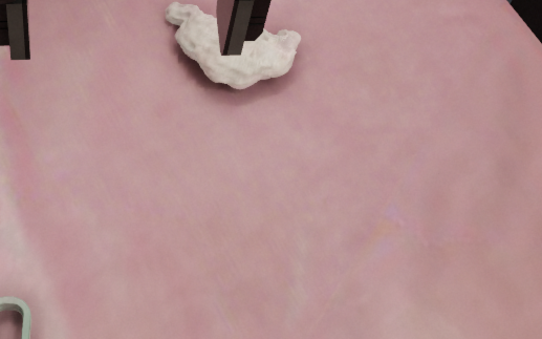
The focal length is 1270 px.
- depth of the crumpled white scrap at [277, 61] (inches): 25
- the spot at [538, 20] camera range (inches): 35
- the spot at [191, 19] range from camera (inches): 26
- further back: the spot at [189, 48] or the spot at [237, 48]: spot at [189, 48]
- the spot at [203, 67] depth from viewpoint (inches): 25
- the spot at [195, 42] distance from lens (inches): 25
